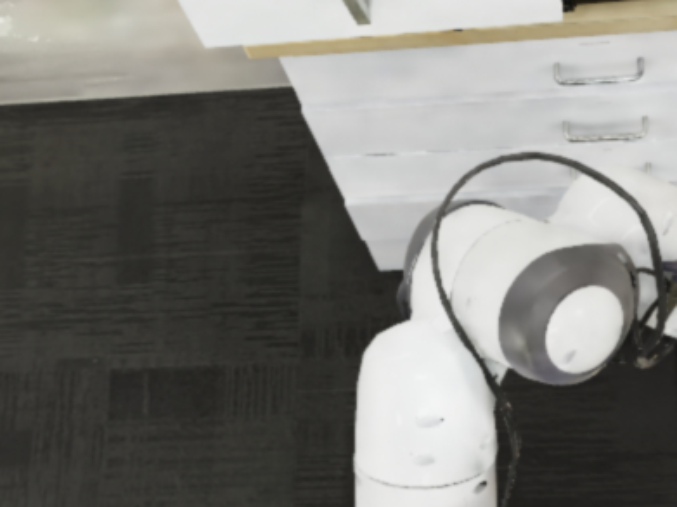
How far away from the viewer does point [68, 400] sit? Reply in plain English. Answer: The camera is separated from point [68, 400] by 2.88 meters.
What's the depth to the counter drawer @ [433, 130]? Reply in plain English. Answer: Along the camera's viewing axis, the counter drawer @ [433, 130] is 2.26 meters out.
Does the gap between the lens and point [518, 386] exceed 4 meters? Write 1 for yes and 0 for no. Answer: 0
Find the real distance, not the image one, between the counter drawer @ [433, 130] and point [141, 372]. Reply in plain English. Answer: A string stretched from the counter drawer @ [433, 130] to point [141, 372] would measure 0.84 meters.
